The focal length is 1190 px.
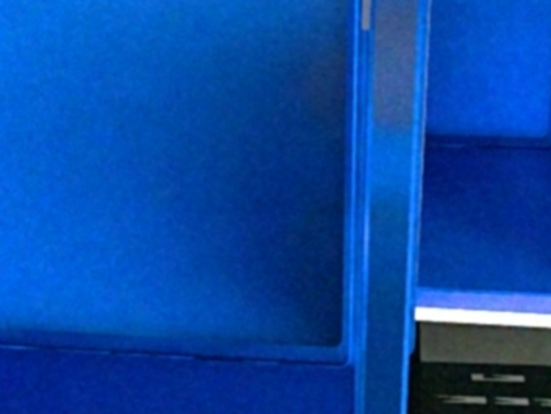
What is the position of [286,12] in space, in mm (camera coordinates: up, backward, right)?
(68, -410, 4)

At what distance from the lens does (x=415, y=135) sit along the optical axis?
248mm

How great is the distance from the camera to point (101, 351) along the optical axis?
1.540 ft

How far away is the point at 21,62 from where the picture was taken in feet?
1.396

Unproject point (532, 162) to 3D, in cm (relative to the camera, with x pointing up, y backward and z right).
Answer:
(2.4, -64.7, 13.9)

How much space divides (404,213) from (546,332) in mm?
1389

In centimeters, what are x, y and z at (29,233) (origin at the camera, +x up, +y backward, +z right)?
(-1.0, -45.7, -9.5)

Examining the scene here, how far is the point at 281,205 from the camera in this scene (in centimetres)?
44.4

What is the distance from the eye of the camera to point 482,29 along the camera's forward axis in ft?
2.103

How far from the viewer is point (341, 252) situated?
17.76 inches

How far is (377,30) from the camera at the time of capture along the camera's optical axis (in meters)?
0.238

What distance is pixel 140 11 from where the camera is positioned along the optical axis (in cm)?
41.4

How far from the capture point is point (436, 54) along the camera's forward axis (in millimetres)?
649
